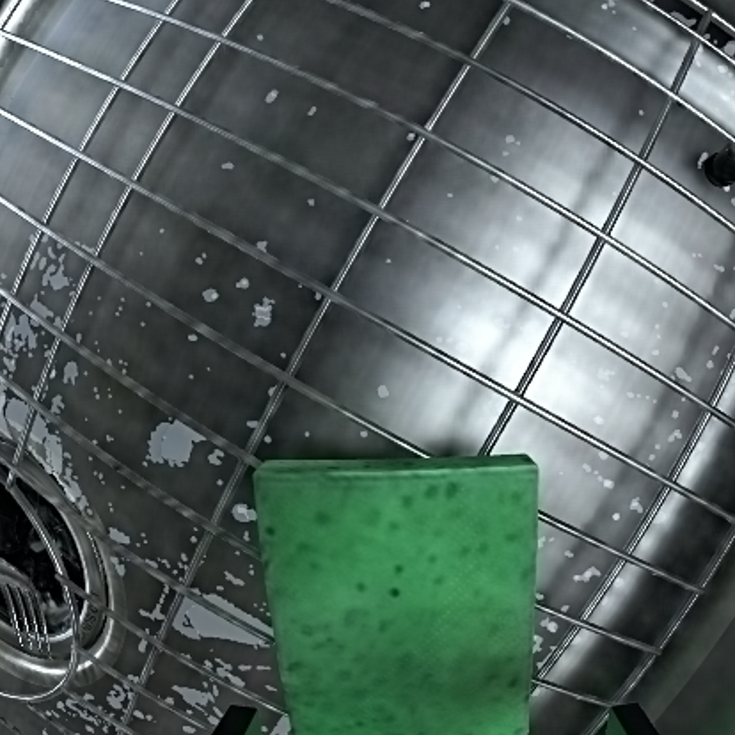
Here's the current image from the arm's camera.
How should I move — left/right, up/down — so the gripper aims at the spot at <574, 341>? In centimeters, please.
Answer:
Right by 4.9 cm, then up by 10.2 cm.
Along the approach direction, how far is the green sponge located at <418, 629> past the fingertips? In centimeters, please.
Answer:
Roughly 2.0 cm.
For the next grasp on the spot at <632, 497>, shift left or shift right?
Answer:
Right.
How far is the spot at <487, 343> from where the fingertips are? In centimeters, please.
Answer:
Roughly 11.8 cm.
